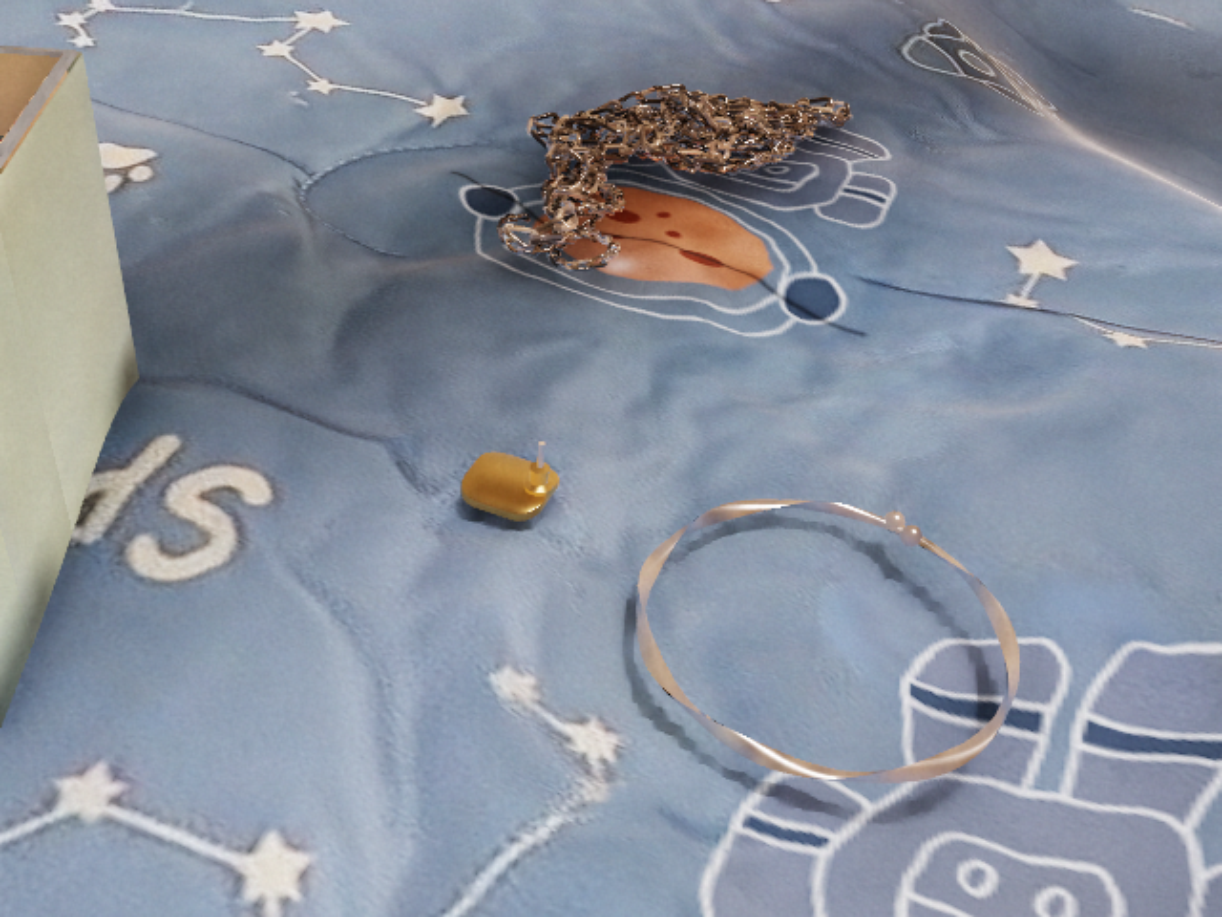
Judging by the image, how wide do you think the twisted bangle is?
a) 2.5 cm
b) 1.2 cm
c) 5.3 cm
c) 5.3 cm

